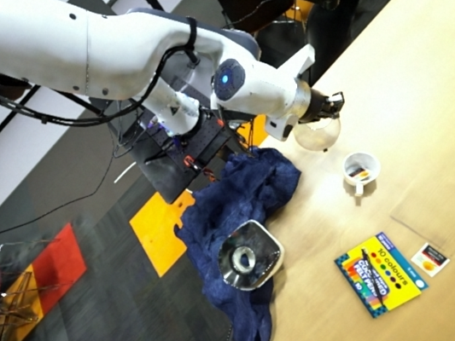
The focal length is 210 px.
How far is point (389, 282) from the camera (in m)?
0.558
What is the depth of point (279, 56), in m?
1.892
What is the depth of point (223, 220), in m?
0.757
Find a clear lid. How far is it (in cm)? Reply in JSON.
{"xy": [308, 135], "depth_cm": 56.5}
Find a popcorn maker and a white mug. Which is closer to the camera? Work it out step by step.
Popcorn maker: at (233, 270), depth ≈ 52.8 cm
White mug: at (360, 158), depth ≈ 64.0 cm
Compare the depths: 52.8 < 64.0
Closer: popcorn maker
